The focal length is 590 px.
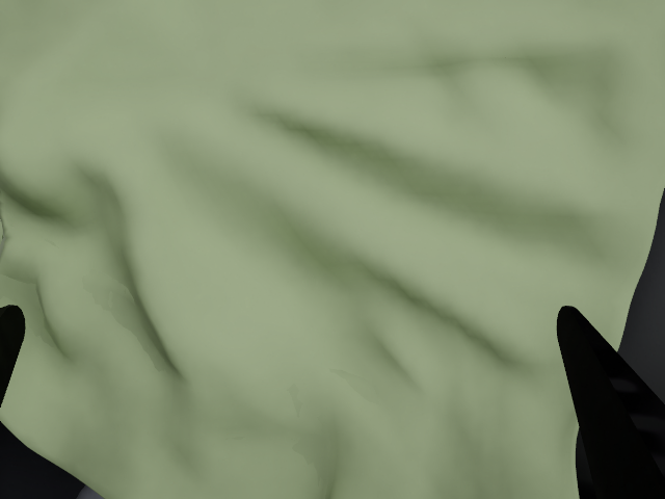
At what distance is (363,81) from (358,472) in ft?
0.34

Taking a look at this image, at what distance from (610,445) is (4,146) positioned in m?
0.16

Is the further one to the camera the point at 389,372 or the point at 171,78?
the point at 171,78

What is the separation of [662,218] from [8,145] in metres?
0.17

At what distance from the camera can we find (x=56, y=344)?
0.17 meters

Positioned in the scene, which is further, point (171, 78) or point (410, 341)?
point (171, 78)

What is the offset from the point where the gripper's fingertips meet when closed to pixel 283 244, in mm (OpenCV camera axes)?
(-7, -7, 61)

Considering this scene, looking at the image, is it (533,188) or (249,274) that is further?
(249,274)

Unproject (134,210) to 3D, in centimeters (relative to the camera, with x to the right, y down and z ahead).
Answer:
(-5.3, -1.1, 15.9)

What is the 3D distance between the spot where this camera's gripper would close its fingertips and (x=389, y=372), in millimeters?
58

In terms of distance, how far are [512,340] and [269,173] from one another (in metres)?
0.08

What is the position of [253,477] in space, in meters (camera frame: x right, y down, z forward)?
(-0.021, 0.060, 0.156)

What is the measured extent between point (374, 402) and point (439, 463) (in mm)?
21

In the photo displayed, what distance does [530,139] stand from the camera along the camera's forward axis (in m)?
0.15

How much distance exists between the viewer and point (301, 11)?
0.568ft

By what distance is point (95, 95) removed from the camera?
0.17 metres

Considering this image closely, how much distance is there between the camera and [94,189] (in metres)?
0.17

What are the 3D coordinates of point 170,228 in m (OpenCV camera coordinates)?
(-0.044, -0.006, 0.161)

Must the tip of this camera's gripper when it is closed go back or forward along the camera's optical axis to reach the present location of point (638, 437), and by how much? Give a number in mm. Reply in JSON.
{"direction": "back", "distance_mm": 31}

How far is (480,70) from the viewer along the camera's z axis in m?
0.16

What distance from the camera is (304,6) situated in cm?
17.4

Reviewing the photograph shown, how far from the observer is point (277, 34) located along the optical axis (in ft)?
0.56

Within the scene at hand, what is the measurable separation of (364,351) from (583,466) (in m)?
0.06

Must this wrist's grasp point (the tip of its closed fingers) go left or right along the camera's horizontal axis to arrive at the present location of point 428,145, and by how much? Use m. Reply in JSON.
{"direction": "right", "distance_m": 0.032}

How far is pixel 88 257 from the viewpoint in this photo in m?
0.17
